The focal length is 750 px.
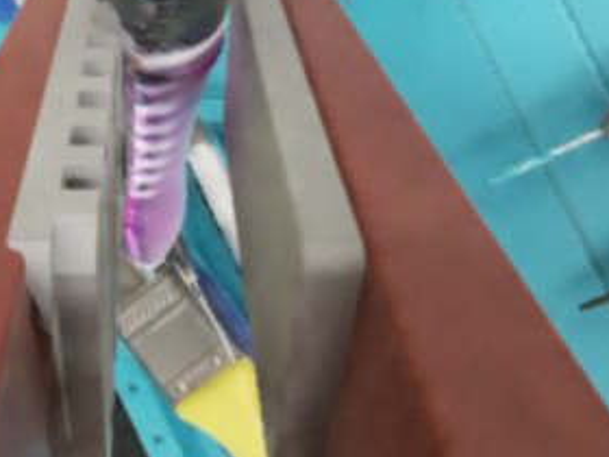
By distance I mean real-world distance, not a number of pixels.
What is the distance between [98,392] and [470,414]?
2.0 centimetres

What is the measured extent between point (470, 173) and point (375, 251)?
15.8cm

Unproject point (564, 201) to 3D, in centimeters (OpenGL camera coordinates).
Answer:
(5.9, 0.7, -18.9)

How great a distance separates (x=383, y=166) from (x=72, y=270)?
0.057ft

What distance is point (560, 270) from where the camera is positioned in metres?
0.191

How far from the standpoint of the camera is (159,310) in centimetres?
18.8

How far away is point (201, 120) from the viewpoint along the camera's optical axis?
0.594ft

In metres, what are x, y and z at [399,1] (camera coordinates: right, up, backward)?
(0.022, 0.055, -0.182)

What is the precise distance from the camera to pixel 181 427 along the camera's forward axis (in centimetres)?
21.2

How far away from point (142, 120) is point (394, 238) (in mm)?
40

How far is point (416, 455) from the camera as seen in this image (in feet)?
0.099

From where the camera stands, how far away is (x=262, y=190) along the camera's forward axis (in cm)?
4.9

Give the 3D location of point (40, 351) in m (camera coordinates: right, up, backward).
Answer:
(-0.013, -0.006, -0.036)

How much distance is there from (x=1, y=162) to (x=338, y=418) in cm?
2.3

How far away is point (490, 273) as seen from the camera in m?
0.035

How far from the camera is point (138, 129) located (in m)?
0.072

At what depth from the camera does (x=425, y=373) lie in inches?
1.20

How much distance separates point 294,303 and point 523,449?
13 mm
